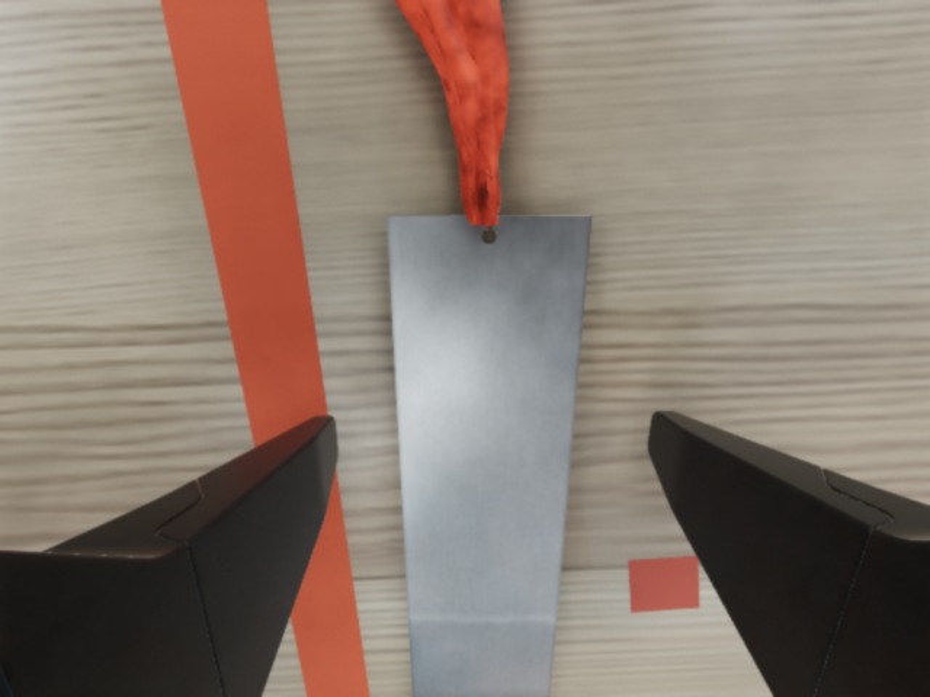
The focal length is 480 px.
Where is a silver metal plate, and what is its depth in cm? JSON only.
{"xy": [480, 494], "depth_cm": 12.7}
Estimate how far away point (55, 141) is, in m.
0.10
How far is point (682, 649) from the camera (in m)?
0.15
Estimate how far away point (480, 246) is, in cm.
10.5
